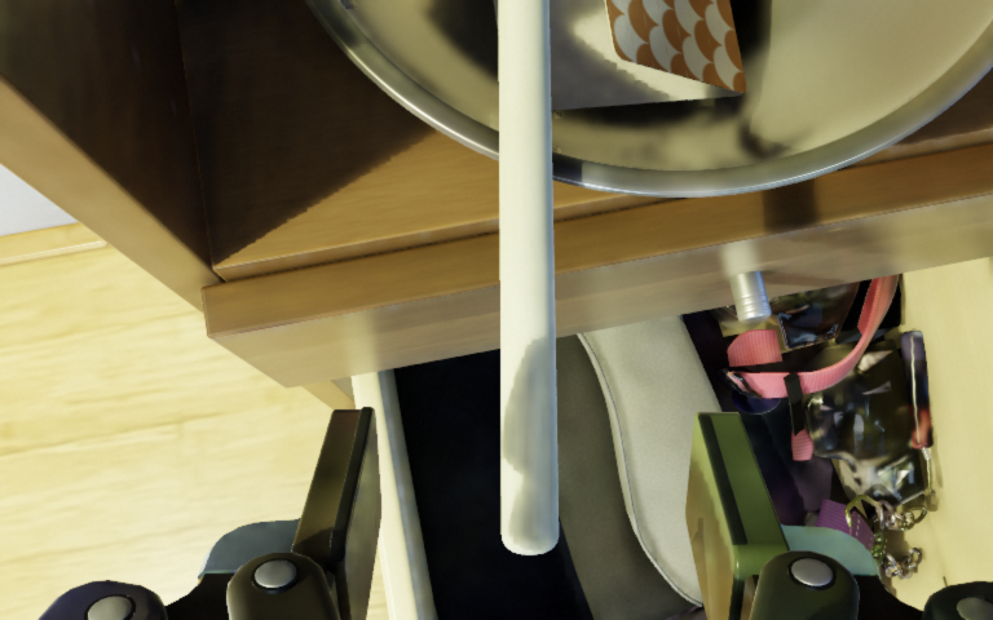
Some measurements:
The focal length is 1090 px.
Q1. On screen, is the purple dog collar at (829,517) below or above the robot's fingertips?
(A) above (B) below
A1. B

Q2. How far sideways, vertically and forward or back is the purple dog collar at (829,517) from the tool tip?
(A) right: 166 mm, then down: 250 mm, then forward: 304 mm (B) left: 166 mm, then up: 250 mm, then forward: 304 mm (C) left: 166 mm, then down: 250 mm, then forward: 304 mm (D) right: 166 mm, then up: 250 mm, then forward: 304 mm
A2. A

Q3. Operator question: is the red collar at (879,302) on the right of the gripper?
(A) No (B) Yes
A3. B

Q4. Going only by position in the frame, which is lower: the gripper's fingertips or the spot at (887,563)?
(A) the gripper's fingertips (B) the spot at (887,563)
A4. B

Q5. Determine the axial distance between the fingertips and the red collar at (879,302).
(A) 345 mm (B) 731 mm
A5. A

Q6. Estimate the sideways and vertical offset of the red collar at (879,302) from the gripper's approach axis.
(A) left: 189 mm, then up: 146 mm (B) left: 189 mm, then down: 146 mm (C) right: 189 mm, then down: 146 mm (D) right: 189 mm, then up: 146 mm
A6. C

